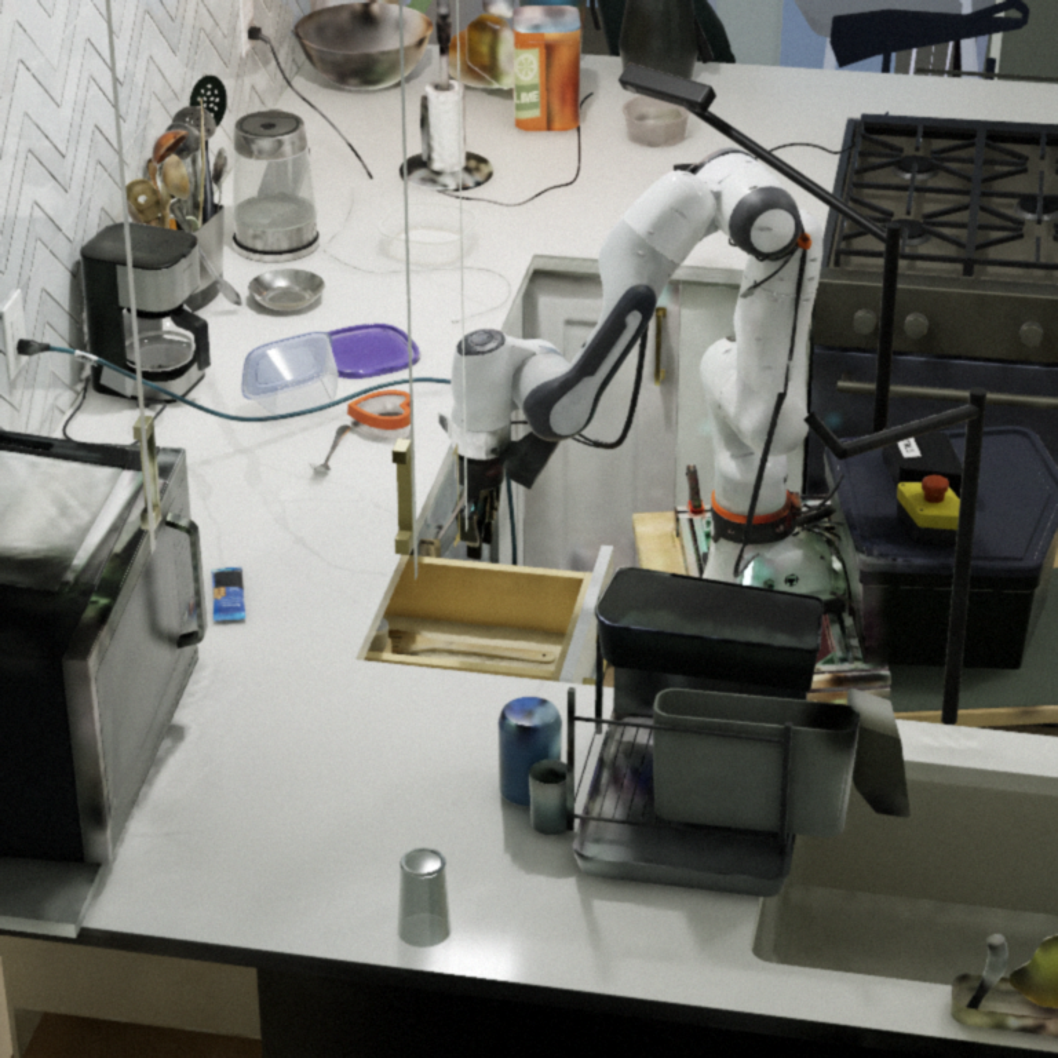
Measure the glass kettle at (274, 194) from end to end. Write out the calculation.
True size ≈ 25.4 cm
Opposite edges: (274, 109), (274, 252)
Size in the image = 252 - 109 = 143 px
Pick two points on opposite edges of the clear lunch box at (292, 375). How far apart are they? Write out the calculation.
True size ≈ 15.9 cm
Opposite edges: (242, 388), (336, 364)
Size in the image = √((336 - 242)² + (388 - 364)²) = 97 px
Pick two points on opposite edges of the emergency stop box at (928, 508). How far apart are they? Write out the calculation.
True size ≈ 10.4 cm
Opposite edges: (928, 475), (928, 545)
Size in the image = 545 - 475 = 70 px
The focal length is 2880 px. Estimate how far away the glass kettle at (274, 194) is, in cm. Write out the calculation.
Distance from the camera = focal length × true size / size in the image = 2880 × 25.4 / 143 = 511.6 cm
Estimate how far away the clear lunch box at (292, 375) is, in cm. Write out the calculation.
Distance from the camera = focal length × true size / size in the image = 2880 × 15.9 / 97 = 472.1 cm
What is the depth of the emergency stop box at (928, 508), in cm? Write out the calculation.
Distance from the camera = focal length × true size / size in the image = 2880 × 10.4 / 70 = 427.9 cm
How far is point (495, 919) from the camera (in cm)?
358.3
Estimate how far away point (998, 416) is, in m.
5.149
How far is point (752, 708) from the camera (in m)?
3.647
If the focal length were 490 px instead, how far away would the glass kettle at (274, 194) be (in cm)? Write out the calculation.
Distance from the camera = focal length × true size / size in the image = 490 × 25.4 / 143 = 87.0 cm
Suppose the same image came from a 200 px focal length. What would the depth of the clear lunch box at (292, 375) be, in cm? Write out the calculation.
Distance from the camera = focal length × true size / size in the image = 200 × 15.9 / 97 = 32.8 cm
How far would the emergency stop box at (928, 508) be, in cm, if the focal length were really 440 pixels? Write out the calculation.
Distance from the camera = focal length × true size / size in the image = 440 × 10.4 / 70 = 65.4 cm
